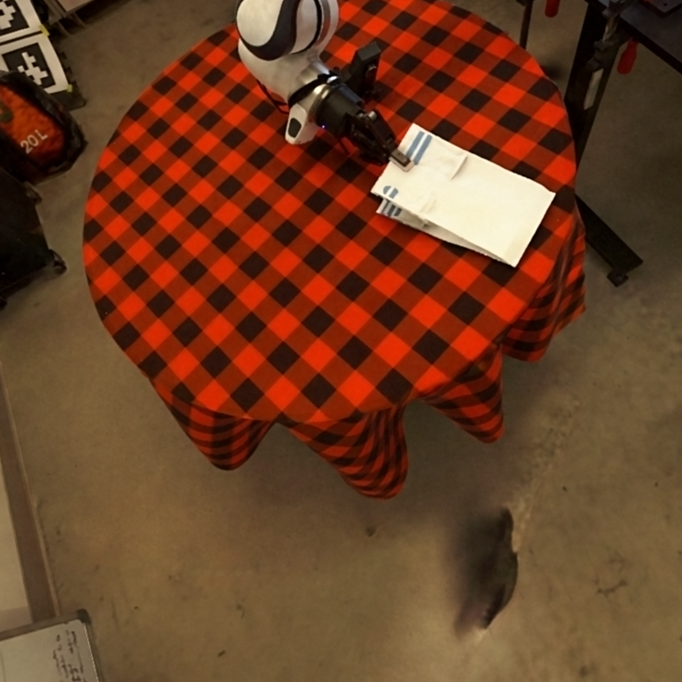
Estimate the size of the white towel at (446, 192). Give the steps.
Real size ≈ 24.9 cm
Opposite edges: (388, 164), (533, 234)
Apparent size = √((533 − 388)² + (234 − 164)²) = 161 px
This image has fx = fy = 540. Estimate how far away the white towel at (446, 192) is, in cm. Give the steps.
Distance from the camera = focal length × real size / apparent size = 540 × 24.9 / 161 = 83.5 cm
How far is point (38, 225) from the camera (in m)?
2.06
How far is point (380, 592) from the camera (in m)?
1.36
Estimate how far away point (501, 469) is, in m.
1.41
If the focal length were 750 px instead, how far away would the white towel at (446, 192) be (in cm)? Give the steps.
Distance from the camera = focal length × real size / apparent size = 750 × 24.9 / 161 = 116.0 cm
